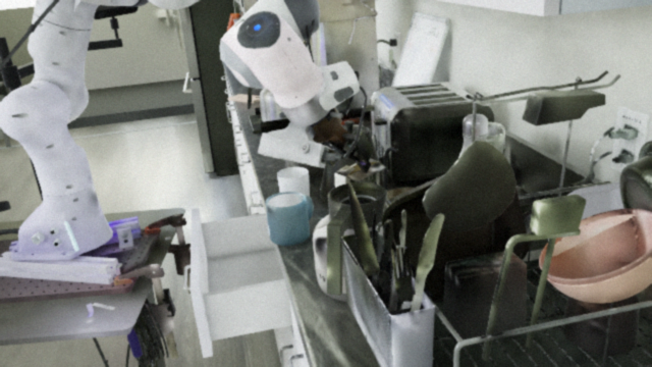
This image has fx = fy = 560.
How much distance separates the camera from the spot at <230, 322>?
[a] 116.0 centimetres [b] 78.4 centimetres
a
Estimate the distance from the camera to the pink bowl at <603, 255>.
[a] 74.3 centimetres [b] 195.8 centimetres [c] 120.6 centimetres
a
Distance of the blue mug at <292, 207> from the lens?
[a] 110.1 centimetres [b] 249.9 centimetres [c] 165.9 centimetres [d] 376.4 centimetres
a
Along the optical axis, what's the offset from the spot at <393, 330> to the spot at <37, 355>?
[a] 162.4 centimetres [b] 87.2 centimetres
a
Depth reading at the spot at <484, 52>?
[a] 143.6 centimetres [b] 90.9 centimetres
a
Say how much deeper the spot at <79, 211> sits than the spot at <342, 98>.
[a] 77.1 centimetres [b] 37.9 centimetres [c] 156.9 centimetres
b
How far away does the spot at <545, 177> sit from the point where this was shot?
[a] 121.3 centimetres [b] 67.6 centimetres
a
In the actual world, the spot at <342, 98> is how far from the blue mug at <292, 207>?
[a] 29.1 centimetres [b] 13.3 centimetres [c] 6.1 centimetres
a
